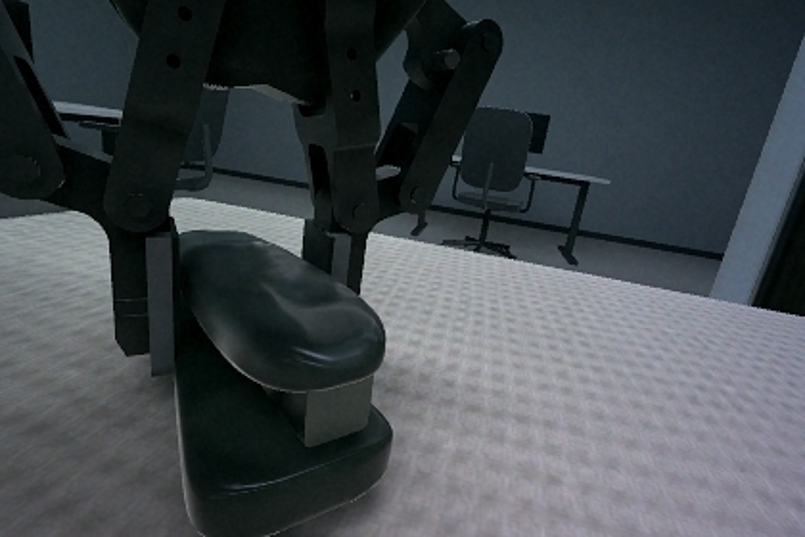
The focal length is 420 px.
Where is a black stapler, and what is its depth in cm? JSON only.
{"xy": [282, 321], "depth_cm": 7.8}
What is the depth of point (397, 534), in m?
0.083
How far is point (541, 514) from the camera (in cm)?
9.2
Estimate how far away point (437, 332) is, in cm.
17.4
